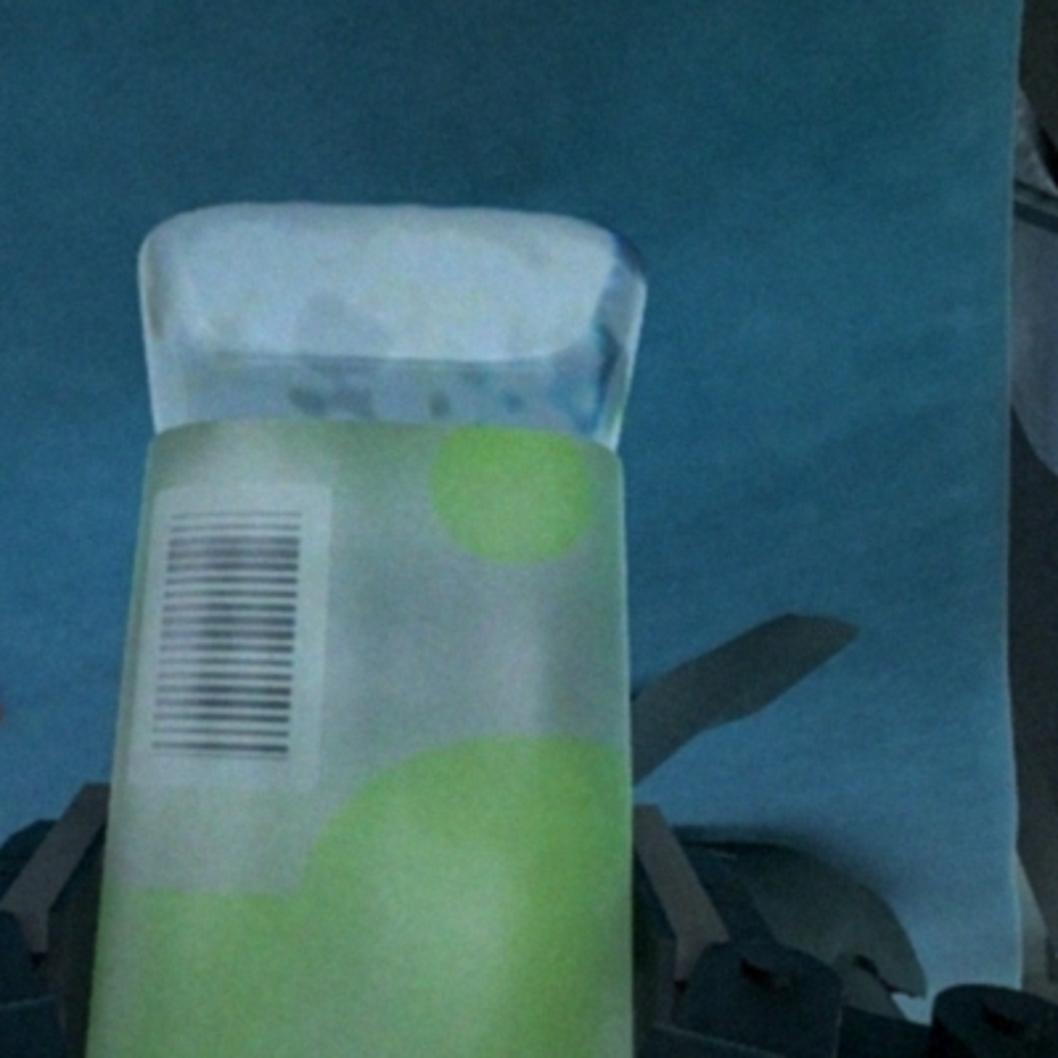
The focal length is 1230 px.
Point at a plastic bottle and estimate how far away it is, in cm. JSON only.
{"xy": [384, 469], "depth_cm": 12.8}
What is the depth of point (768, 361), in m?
0.240
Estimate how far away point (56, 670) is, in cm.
32.2
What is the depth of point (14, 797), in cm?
39.1
